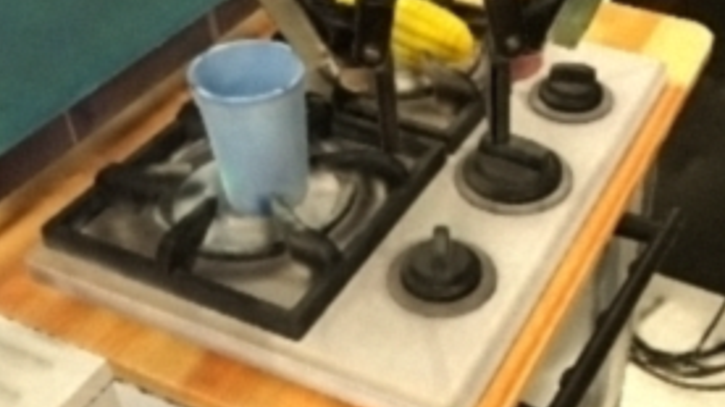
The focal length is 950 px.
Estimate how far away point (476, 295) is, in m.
0.41
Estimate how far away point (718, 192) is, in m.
1.15
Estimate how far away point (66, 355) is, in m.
0.40
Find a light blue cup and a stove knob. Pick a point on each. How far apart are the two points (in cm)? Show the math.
Light blue cup: at (258, 148), depth ≈ 41.1 cm
Stove knob: at (434, 258), depth ≈ 40.2 cm
Gap across the image ≈ 9.0 cm
Depth gap = 41.1 - 40.2 = 0.9 cm
Total distance = sqrt(gap across the image^2 + depth gap^2) = sqrt(9.0^2 + 0.9^2) = 9.0 cm
